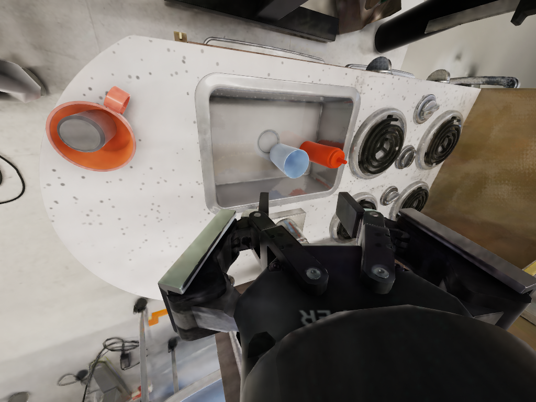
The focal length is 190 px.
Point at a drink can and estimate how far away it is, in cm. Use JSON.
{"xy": [91, 128], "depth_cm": 14.8}
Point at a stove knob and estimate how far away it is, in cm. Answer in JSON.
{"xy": [428, 110], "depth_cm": 36.1}
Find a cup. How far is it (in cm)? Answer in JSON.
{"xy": [290, 157], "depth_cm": 36.4}
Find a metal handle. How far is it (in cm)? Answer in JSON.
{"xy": [487, 79], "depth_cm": 44.3}
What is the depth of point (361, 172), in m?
0.371
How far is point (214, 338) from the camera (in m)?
1.432
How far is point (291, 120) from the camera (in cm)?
34.7
